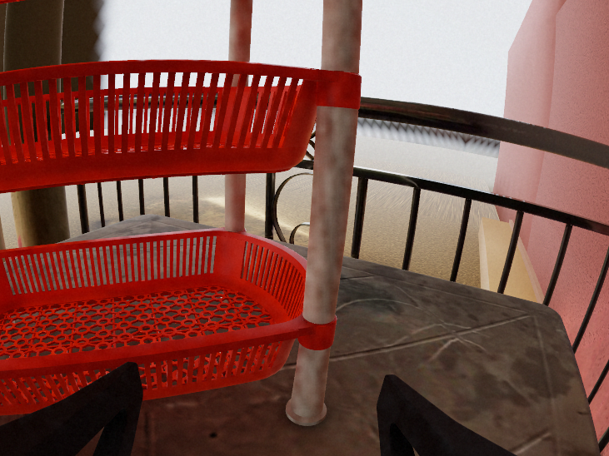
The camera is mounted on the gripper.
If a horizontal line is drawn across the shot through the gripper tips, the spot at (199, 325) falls above it.
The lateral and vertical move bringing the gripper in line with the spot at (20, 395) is 163 mm to the left and 87 mm down.
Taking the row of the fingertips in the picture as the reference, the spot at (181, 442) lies below it.
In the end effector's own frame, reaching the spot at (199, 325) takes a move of 67 mm to the left, 122 mm down and 203 mm forward.
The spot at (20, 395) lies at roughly 206 mm from the camera.
